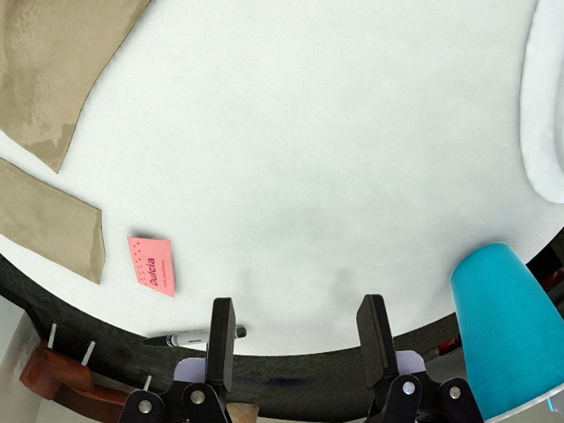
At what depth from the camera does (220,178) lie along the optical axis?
0.141m

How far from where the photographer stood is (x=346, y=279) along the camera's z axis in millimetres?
195

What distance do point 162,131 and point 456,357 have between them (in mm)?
481

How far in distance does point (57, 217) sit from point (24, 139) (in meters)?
0.061

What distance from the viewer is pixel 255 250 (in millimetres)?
175

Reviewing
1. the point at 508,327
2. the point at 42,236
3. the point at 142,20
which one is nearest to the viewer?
the point at 142,20

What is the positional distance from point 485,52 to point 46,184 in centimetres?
25.5

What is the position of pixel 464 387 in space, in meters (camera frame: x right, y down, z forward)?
(0.068, 0.064, 0.074)

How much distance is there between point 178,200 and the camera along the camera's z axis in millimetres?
149

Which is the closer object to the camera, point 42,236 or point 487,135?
point 487,135

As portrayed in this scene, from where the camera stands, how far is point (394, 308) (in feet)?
0.738

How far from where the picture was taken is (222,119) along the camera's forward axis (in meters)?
0.120

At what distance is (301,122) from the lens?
12.1cm

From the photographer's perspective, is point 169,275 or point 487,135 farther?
point 169,275

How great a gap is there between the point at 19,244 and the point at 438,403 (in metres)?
0.313

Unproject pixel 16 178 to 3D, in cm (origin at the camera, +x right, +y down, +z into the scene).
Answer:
(-17.9, -2.5, 13.0)

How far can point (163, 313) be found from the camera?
23.5 cm
